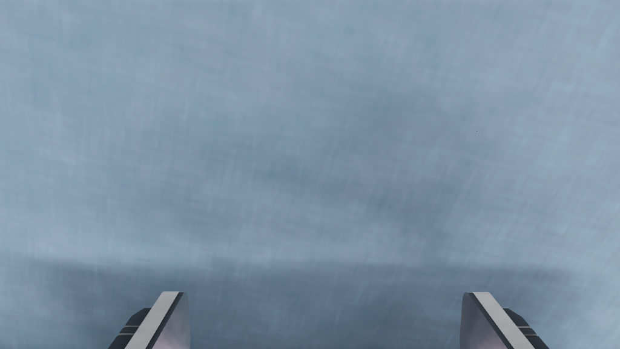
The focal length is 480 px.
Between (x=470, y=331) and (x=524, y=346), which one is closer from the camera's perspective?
(x=524, y=346)

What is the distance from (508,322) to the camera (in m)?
0.129

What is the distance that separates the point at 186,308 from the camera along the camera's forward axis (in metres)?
0.148

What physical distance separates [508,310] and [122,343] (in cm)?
10.9

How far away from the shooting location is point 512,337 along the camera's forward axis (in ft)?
0.397

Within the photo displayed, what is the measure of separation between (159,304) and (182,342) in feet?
0.049

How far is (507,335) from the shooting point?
0.122 m

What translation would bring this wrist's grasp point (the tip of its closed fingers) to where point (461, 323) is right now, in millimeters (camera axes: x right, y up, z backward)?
(43, -3, 6)

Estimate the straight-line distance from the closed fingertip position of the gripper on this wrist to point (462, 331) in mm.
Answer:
44

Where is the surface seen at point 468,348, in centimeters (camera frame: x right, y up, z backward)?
(4.7, -5.2, -14.5)

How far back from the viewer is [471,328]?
142 millimetres

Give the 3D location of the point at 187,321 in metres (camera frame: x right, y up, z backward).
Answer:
(-0.038, -0.045, -0.150)

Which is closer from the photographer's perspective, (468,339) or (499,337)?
(499,337)

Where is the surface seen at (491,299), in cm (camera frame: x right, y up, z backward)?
(5.3, -3.6, -14.2)

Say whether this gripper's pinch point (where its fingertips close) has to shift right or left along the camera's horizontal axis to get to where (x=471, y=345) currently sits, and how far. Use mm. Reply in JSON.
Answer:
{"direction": "right", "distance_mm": 43}

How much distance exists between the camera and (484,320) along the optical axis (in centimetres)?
13.2

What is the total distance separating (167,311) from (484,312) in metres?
0.088

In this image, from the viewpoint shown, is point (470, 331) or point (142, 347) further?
point (470, 331)

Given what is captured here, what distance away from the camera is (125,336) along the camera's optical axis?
0.129 meters

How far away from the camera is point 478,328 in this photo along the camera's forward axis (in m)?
0.137

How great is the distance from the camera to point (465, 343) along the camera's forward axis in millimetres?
147
